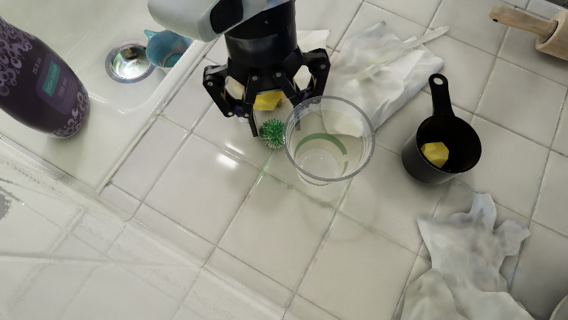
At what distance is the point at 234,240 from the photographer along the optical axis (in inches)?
15.88

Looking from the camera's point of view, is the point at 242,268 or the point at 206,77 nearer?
the point at 206,77

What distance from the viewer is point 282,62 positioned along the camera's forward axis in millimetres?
340

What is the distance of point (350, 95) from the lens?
46.0cm

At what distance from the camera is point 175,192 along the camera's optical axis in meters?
0.422

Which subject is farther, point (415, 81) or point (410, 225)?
point (415, 81)

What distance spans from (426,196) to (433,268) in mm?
91

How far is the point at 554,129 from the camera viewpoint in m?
0.461

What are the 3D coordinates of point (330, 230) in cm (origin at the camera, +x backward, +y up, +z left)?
(-41.0, -8.8, -5.9)

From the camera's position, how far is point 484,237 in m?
0.400

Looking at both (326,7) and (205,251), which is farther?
(326,7)

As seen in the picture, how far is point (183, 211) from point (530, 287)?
43.3 centimetres

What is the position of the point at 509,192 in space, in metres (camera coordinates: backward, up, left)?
(-0.429, -0.042, -0.298)

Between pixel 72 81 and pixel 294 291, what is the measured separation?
1.269 ft

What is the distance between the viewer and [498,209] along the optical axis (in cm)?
42.2

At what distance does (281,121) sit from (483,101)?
297 millimetres

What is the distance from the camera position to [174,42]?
69.8 cm

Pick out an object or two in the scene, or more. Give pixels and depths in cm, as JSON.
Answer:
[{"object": "rolling pin", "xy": [546, 43], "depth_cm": 47.6}, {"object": "crumpled white paper", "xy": [456, 268], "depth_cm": 37.8}, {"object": "plastic utensil", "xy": [392, 54], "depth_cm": 49.0}, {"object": "black measuring cup", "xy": [460, 135], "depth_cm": 41.1}, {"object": "green spiky ball", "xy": [274, 138], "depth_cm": 42.2}, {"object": "clear cup", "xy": [337, 138], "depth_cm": 40.1}]
